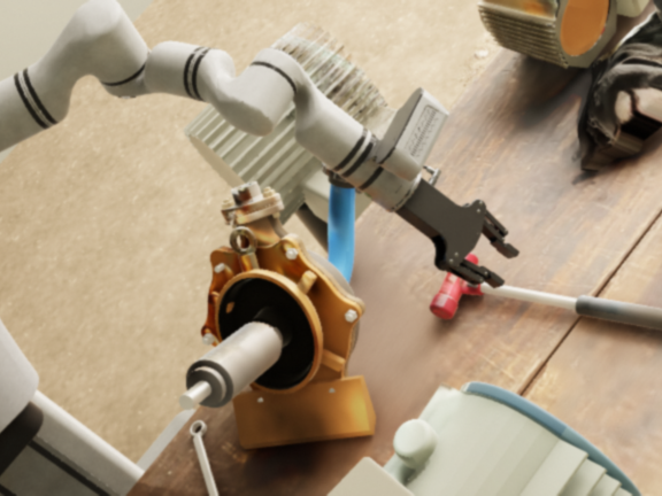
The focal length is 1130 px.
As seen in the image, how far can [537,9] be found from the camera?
1431mm

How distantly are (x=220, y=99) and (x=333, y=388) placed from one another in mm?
369

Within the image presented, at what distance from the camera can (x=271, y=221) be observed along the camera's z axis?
131.4 centimetres

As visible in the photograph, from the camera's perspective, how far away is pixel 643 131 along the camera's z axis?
53.27 inches

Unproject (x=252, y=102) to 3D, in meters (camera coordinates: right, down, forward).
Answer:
(-0.079, -0.147, 1.146)

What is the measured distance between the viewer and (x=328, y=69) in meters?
2.012

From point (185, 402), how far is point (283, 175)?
2.924 ft

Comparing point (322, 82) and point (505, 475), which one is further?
point (322, 82)

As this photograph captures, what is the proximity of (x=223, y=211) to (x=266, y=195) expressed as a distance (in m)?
0.060

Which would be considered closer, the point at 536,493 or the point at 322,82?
the point at 536,493

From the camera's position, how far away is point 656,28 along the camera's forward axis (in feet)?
4.717

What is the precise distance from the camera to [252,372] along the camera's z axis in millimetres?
1215

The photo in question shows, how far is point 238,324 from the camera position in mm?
1351

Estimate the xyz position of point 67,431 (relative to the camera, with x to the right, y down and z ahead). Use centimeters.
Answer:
(-39.3, 27.3, 170.0)

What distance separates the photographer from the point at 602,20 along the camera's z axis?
1.492m

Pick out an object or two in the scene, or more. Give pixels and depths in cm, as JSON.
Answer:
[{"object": "silver ring wrench", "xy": [204, 462], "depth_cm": 137.9}, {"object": "black cloth", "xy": [643, 59], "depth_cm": 135.9}, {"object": "rusty orange pump assembly", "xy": [286, 322], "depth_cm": 131.3}, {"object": "red mallet", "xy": [447, 308], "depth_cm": 133.6}]

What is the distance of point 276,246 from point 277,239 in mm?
17

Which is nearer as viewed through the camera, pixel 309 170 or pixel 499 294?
pixel 499 294
